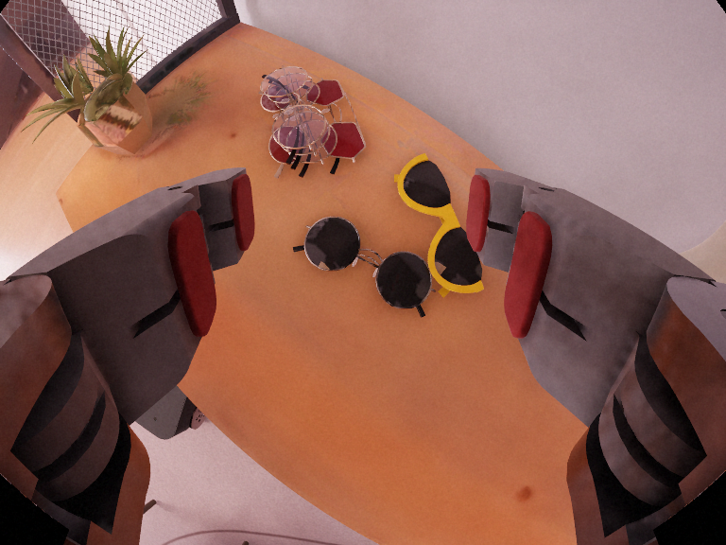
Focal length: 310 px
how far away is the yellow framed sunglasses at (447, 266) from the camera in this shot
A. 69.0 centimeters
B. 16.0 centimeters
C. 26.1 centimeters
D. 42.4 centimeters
C
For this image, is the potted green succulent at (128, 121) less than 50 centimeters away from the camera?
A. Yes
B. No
A
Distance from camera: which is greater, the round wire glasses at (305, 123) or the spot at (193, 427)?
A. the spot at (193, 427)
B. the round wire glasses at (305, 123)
A
